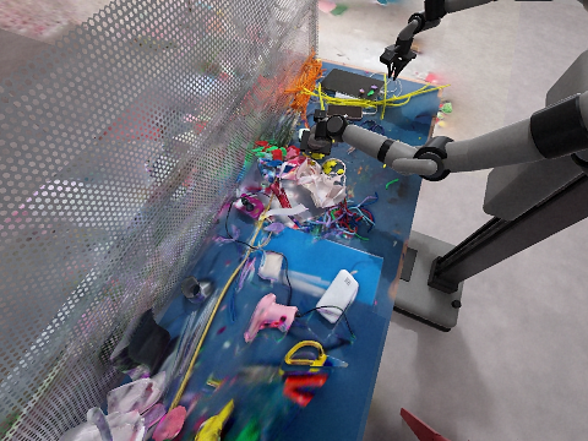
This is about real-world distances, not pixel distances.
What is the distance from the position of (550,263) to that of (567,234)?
28.5 cm

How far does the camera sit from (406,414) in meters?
1.250

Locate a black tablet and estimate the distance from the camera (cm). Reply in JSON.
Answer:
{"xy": [341, 80], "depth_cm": 119.0}

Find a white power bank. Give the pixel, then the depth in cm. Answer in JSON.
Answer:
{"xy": [335, 290], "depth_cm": 75.5}

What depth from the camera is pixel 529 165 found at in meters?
0.598

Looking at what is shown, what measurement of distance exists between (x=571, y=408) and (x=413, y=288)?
96.7 centimetres

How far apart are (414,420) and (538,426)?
2.257ft

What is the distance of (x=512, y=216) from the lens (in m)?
0.726

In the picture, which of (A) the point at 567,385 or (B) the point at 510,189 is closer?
(B) the point at 510,189

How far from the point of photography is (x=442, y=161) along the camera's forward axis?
55.8 cm

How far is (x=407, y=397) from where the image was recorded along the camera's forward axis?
1342 millimetres

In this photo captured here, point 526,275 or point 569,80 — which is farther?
point 526,275

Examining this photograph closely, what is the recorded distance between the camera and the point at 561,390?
1298 millimetres

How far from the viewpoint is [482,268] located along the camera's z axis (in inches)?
42.66

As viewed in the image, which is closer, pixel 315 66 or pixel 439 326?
pixel 315 66

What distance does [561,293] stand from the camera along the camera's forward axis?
150.8cm

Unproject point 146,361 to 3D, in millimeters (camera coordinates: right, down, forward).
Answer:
(-352, 341, 676)

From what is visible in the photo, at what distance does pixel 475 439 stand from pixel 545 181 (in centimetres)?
135.4

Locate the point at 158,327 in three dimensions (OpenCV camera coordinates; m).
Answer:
(-0.330, 0.264, 0.689)
